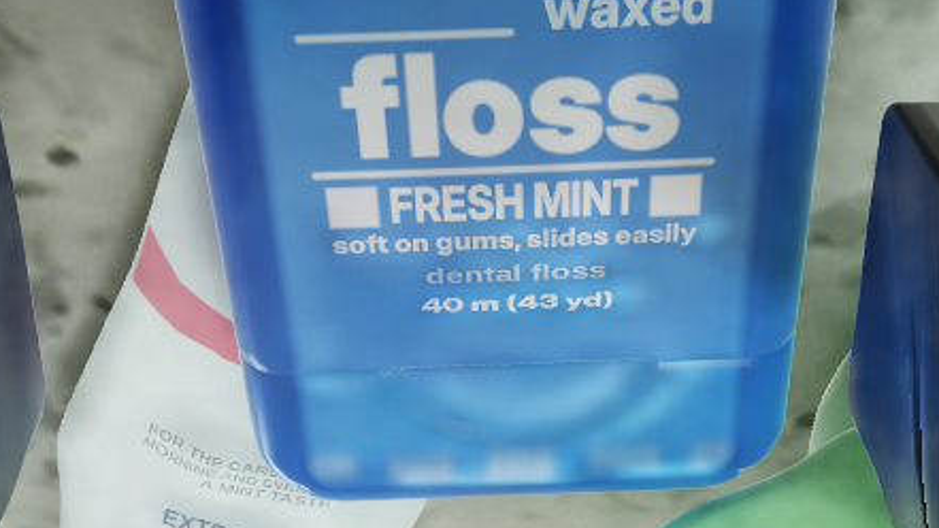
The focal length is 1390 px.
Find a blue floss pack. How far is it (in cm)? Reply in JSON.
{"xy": [394, 86], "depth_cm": 8.4}
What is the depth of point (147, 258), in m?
0.116
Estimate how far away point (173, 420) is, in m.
0.126
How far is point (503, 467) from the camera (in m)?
0.104
